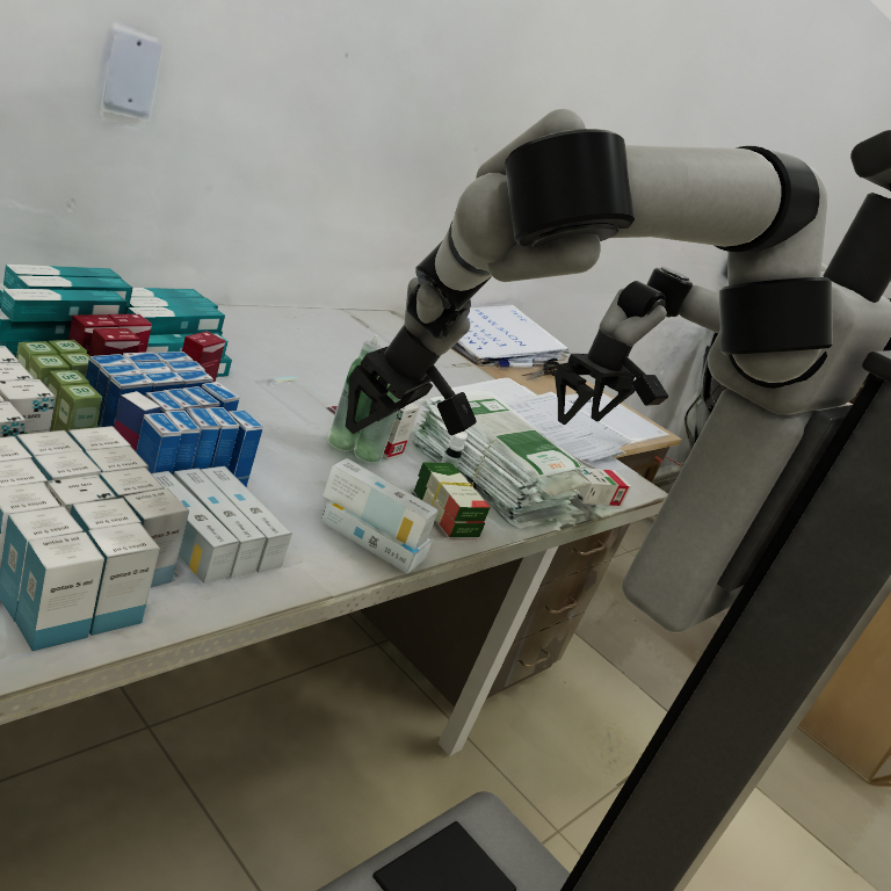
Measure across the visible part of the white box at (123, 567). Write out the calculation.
Actual size ~ 10.0 cm
Endpoints: (123, 524), (125, 627)
Size in pixels = sqrt((125 - 123)**2 + (627 - 524)**2) = 103 px
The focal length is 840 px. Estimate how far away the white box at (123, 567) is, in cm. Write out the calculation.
Distance = focal length * actual size / size in pixels = 840 * 10.0 / 103 = 81.6 cm
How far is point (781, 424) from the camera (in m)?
0.85
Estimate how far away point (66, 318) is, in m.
1.12
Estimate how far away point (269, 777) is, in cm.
165.7
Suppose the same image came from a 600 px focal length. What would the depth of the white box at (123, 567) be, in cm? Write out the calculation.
Distance = focal length * actual size / size in pixels = 600 * 10.0 / 103 = 58.3 cm
